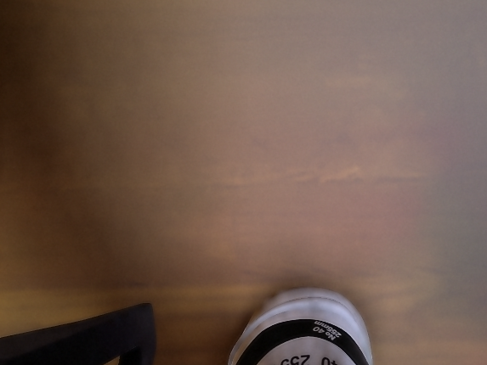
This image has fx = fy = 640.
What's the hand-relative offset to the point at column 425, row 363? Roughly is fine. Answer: I'd say 6 centimeters right, 13 centimeters down and 18 centimeters forward.
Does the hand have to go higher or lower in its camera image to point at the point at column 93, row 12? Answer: Go up.
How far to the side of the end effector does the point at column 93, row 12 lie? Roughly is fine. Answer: Should be 12 centimeters left.
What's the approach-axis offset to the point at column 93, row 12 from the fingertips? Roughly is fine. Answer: Approx. 20 centimeters.
